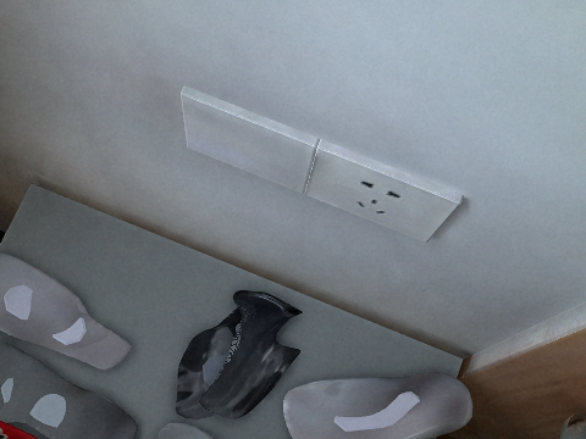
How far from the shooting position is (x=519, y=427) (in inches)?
33.81

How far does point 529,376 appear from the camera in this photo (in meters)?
0.692

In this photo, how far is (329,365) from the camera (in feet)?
2.581

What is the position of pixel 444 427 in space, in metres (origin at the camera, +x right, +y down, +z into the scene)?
(0.132, 0.180, 0.773)

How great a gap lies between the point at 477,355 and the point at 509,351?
0.340ft

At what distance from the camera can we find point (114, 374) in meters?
0.771

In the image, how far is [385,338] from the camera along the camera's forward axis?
2.615 feet

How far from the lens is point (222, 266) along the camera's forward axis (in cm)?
80.5

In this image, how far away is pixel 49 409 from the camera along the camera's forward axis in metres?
0.754

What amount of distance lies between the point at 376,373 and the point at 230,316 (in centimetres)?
14.0

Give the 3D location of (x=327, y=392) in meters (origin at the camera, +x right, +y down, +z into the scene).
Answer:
(0.030, 0.151, 0.774)

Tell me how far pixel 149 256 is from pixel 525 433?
0.403 m

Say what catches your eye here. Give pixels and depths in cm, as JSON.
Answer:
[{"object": "grey sock", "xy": [44, 410], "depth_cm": 75.4}, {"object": "dark grey crumpled cloth", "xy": [239, 349], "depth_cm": 77.7}, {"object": "pale pinkish-grey sock", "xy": [17, 295], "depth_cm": 77.9}]

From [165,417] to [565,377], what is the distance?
33.4cm

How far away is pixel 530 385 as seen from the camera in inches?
28.04
